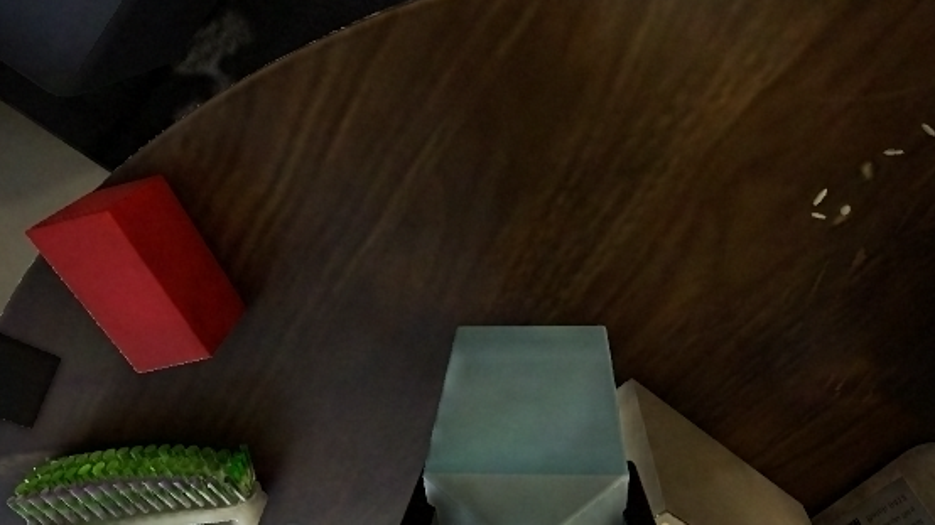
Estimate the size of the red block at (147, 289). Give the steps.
True size ≈ 6.4 cm
Edge pixels: (87, 194), (193, 361)
Apparent size = sqrt((193 - 87)^2 + (361 - 194)^2) = 198 px
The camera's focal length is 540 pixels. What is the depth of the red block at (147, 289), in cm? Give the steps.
Depth = focal length * true size / apparent size = 540 * 6.4 / 198 = 17.5 cm
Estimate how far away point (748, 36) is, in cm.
16.6
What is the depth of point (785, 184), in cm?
19.0
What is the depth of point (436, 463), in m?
0.127
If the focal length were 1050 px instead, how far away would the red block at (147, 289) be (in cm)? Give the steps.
Depth = focal length * true size / apparent size = 1050 * 6.4 / 198 = 33.9 cm
